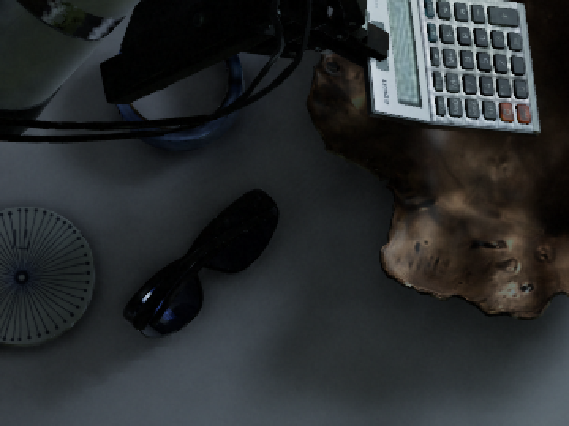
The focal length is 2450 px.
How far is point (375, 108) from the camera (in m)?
1.637
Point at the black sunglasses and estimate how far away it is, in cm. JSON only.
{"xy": [149, 316], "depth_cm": 169.8}
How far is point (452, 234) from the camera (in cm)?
173.4
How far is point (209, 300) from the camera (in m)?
1.753
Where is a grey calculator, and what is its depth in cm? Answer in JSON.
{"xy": [457, 48], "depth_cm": 169.9}
